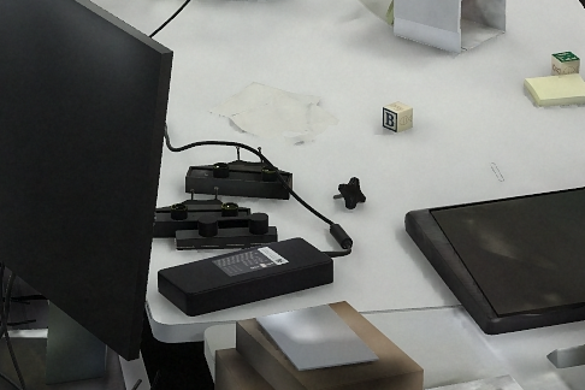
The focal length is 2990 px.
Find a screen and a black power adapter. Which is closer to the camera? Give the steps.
Screen: at (22, 175), depth ≈ 312.6 cm
Black power adapter: at (248, 285), depth ≈ 350.0 cm
Depths: 312.6 < 350.0
Closer to the camera: screen
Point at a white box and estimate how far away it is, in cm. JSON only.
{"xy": [429, 5], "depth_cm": 423.1}
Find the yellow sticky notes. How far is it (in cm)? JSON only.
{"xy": [542, 96], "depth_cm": 405.6}
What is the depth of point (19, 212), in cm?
314.2
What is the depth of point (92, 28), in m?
2.960
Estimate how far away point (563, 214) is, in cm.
366.3
